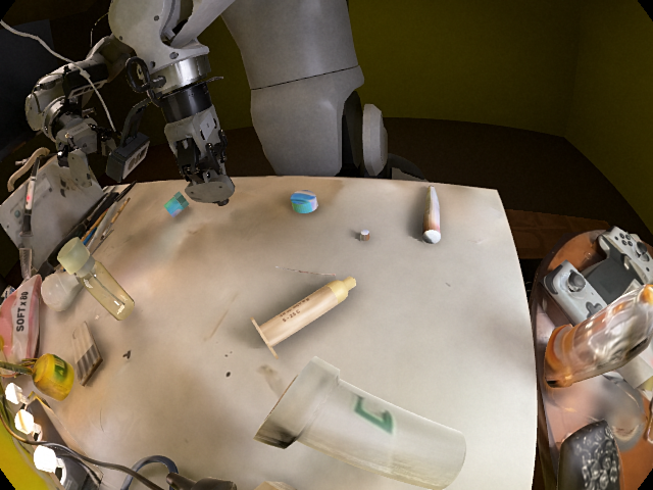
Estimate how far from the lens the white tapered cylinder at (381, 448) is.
~8.2 cm

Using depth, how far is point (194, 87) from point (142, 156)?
~13.0 cm

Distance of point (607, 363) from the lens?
~9.0 cm

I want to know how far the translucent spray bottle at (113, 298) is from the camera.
~21.4 cm

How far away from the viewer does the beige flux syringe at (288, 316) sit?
~19.5 cm

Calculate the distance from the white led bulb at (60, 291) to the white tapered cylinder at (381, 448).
~42.0 cm

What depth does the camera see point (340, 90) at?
~40.7 cm

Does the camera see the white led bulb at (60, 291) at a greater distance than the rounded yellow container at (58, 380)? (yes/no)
yes

